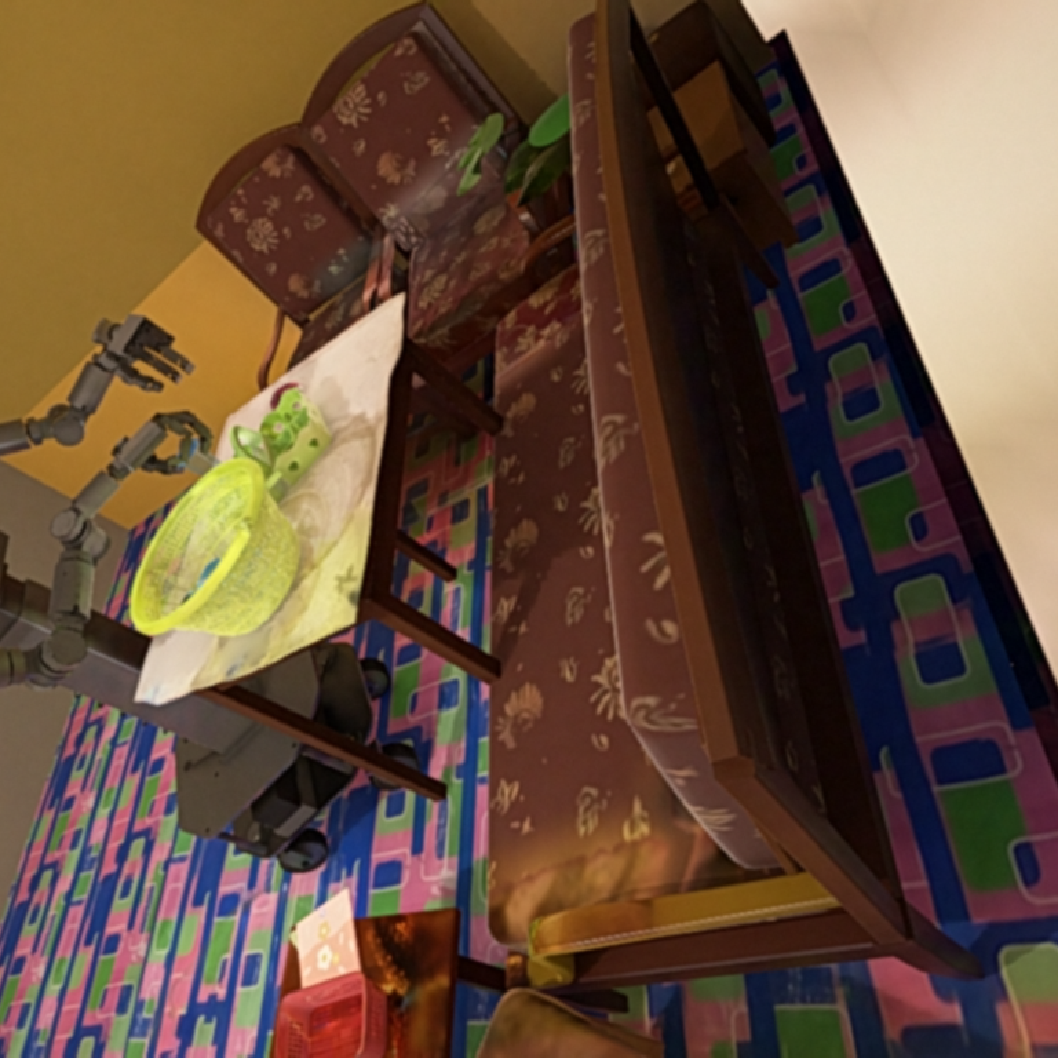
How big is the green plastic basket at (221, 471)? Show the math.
Physical span ≈ 27.9 cm
Edges: (173, 628), (271, 497)
Span in the image = √((271 − 173)² + (628 − 497)²) = 164 px
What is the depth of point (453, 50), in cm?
262.9
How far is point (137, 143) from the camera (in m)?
3.113
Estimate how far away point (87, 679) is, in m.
2.013
